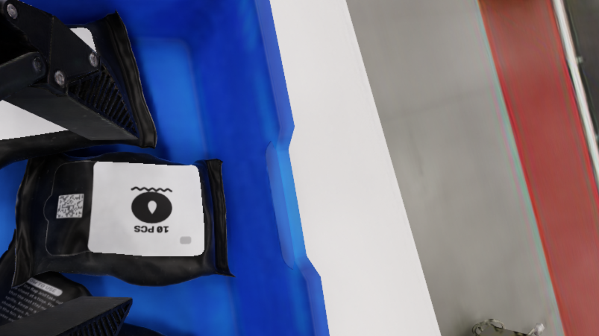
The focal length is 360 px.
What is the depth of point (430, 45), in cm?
164.0
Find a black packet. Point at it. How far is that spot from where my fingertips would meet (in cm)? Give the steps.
Where the fingertips would meet: pixel (123, 217), depth ≈ 19.3 cm
Black packet: pixel (63, 197), depth ≈ 19.7 cm
Forward = object depth − fingertip depth = 19.7 − 19.3 = 0.4 cm
Right of the fingertips ≈ -3.4 cm
Down from the fingertips ≈ -1.0 cm
Distance = √(forward² + right² + down²) = √(0.4² + (-3.4)² + (-1.0)²) = 3.6 cm
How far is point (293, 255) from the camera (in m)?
0.22
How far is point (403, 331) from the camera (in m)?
0.35
